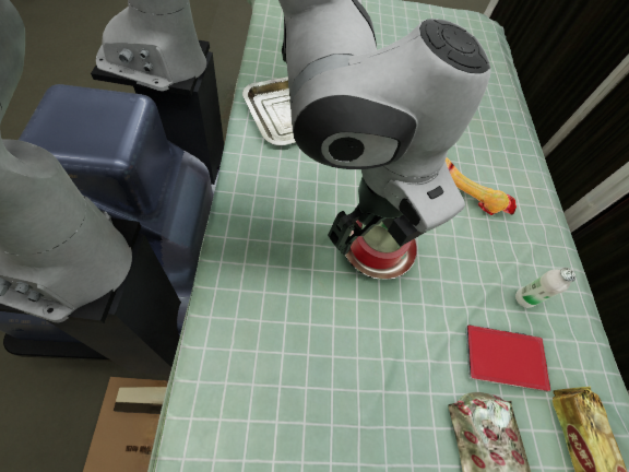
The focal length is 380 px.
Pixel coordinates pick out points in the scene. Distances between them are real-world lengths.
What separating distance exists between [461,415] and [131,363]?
0.77 meters

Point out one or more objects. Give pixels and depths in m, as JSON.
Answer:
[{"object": "golden biscuit pack", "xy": [597, 438], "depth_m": 0.524}, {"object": "shallow silver dish", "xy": [364, 269], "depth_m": 0.660}, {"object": "white bottle", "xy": [548, 283], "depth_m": 0.589}, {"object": "orange rubber chicken", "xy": [488, 200], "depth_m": 0.731}, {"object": "silver snack pack", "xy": [481, 423], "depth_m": 0.527}]

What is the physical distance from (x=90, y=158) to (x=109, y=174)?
0.130 feet

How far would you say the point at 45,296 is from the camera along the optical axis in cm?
55.2

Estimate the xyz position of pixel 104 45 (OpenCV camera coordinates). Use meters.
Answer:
(-0.423, -0.385, 0.780)

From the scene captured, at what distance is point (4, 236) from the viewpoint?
0.42m

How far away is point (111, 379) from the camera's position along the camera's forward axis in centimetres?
118.1

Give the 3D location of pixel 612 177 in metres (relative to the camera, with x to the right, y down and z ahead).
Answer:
(0.685, -0.134, 0.852)

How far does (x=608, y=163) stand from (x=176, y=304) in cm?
109.8

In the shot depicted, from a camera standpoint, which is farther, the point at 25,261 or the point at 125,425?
the point at 125,425

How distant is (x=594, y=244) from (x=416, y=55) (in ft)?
2.99

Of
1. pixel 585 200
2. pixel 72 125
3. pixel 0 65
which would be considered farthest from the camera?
pixel 585 200

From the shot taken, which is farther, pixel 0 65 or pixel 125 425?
pixel 125 425

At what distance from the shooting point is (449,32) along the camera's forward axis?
0.32 m

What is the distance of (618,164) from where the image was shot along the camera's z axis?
0.86 m

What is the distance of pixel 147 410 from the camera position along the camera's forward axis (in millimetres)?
1119

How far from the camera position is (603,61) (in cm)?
112.0

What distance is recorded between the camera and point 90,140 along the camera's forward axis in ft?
2.28
